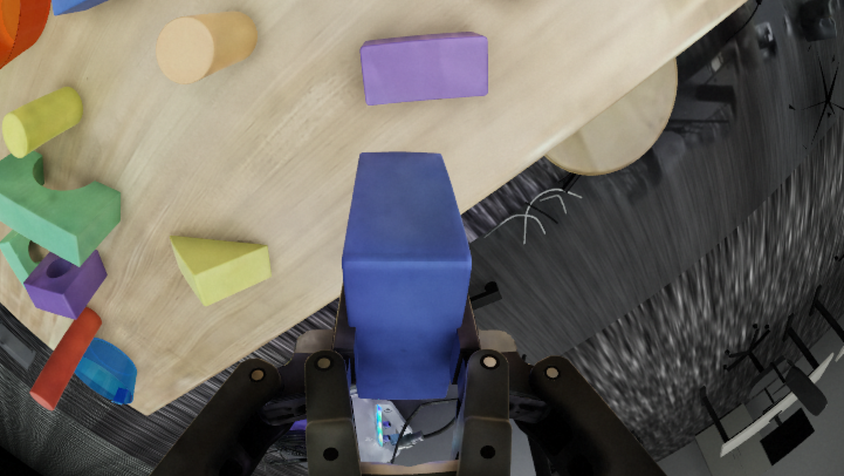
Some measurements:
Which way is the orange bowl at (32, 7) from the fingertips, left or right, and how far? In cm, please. left 29.3 centimetres
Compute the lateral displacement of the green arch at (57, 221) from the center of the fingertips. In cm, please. left 28.8 centimetres
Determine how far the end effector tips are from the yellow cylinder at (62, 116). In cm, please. 31.3 centimetres
